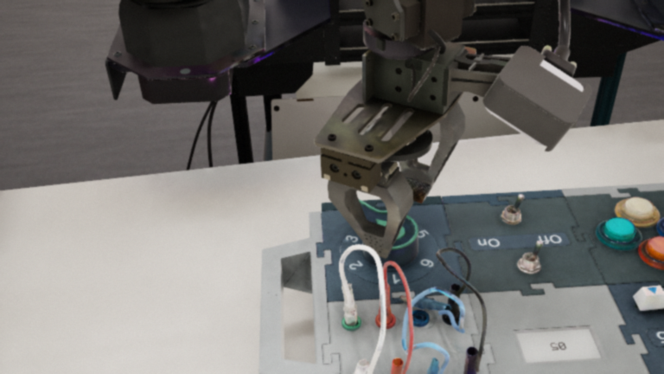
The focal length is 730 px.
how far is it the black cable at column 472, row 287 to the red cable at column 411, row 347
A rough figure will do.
around 5 cm
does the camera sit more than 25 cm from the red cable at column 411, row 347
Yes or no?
yes
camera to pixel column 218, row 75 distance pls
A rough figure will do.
around 73 cm
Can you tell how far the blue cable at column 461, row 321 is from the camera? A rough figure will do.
around 45 cm
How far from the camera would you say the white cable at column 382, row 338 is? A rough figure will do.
around 41 cm
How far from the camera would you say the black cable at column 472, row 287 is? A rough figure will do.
around 43 cm
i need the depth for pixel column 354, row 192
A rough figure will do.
around 48 cm
